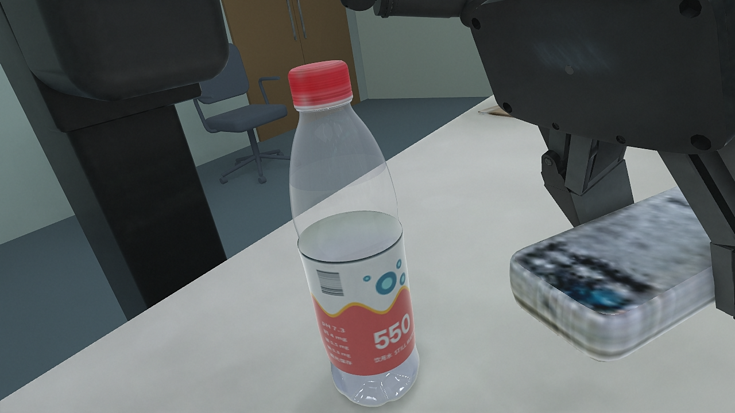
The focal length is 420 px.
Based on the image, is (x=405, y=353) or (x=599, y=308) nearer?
(x=599, y=308)

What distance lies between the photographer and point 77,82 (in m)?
0.400

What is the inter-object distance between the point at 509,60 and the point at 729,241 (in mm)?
90

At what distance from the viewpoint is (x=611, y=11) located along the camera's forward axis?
9.9 cm

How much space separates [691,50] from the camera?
90 mm

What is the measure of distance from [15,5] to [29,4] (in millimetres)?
41

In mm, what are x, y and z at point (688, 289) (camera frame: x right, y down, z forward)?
(109, 28, 143)

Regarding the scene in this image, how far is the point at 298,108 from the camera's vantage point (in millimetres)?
219

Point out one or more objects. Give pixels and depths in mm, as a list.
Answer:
- clear water bottle [330,178]: 219 mm

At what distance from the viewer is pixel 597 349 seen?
0.140m

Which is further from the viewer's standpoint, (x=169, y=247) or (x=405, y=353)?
(x=169, y=247)

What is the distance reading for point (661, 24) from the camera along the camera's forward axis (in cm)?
9.2

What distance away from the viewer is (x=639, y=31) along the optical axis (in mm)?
97

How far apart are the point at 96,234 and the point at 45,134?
0.163 m

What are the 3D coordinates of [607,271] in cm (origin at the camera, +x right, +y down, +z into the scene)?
(8.8, 2.4, 15.4)

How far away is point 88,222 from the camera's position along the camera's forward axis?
661 mm

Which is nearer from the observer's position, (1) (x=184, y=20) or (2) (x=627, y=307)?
(2) (x=627, y=307)

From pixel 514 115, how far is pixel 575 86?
3.6 cm
